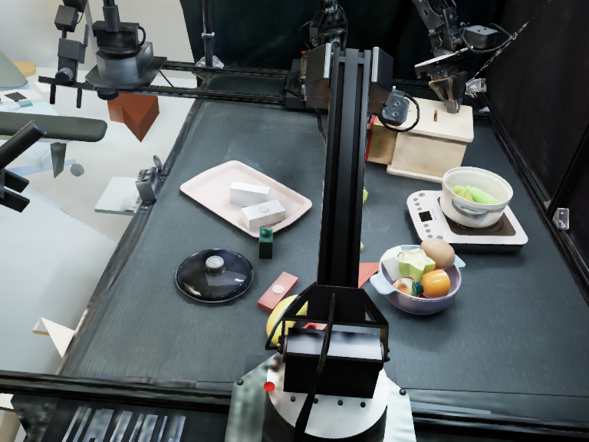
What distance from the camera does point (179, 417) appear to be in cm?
60.4

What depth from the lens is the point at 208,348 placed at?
68.3 cm

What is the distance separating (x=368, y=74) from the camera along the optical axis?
53.7cm

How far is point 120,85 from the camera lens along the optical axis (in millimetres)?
1261

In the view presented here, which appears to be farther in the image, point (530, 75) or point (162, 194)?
point (530, 75)

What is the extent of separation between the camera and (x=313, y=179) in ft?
3.375

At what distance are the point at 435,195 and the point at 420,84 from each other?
0.579m

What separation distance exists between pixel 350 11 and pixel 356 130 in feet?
3.127

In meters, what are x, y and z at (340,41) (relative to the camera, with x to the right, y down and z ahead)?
(0.111, -0.435, 1.236)

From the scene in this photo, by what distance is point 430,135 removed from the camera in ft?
3.243

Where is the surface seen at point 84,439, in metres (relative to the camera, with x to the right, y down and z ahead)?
(-0.237, 0.246, 0.575)

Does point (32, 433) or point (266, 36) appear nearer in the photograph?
point (32, 433)

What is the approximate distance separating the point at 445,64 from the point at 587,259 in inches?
17.43

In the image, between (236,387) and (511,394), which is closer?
(236,387)

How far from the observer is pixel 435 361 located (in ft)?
2.263

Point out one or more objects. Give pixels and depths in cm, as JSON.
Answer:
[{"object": "black round pot lid", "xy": [227, 266], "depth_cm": 78.5}, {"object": "green fruit", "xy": [417, 259], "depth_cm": 72.2}]

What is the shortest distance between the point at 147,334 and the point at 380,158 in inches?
23.71

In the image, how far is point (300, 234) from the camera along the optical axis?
34.92 inches
